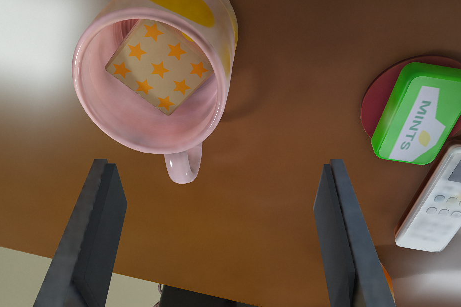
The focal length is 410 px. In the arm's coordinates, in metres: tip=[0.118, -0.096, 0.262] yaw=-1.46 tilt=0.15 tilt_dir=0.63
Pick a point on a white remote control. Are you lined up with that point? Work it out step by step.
White remote control: pixel (453, 199)
Where the gripper would land: (245, 1)
Gap right in the picture ≈ 0.199 m
Gap up in the picture ≈ -0.169 m
Picture right, in the arm's axes = (cos(yaw), sin(yaw)) = (cos(-1.46), sin(-1.46)) = (0.111, -0.994)
Picture up, in the arm's axes = (-sin(yaw), cos(yaw)) = (0.994, 0.111)
Move = gap right · picture right + gap up · picture up = 0.199 · (0.111, -0.994) + (-0.169) · (0.994, 0.111) = (-0.146, -0.217) m
Target = tip + move = (0.118, -0.096) + (-0.146, -0.217) = (-0.028, -0.313) m
Length of the move = √((-0.146)² + (-0.217)²) = 0.262 m
Lined up (within 0.02 m)? 0.262 ≥ 0.02, so no
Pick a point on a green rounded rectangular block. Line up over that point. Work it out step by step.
Green rounded rectangular block: pixel (401, 125)
Where the gripper would land: (245, 1)
Gap right in the picture ≈ 0.130 m
Gap up in the picture ≈ -0.088 m
Picture right, in the arm's axes = (cos(yaw), sin(yaw)) = (cos(-1.46), sin(-1.46)) = (0.111, -0.994)
Picture up, in the arm's axes = (-sin(yaw), cos(yaw)) = (0.994, 0.111)
Move = gap right · picture right + gap up · picture up = 0.130 · (0.111, -0.994) + (-0.088) · (0.994, 0.111) = (-0.073, -0.139) m
Target = tip + move = (0.118, -0.096) + (-0.073, -0.139) = (0.045, -0.235) m
Length of the move = √((-0.073)² + (-0.139)²) = 0.157 m
Lined up to begin with (within 0.02 m)? 0.157 ≥ 0.02, so no
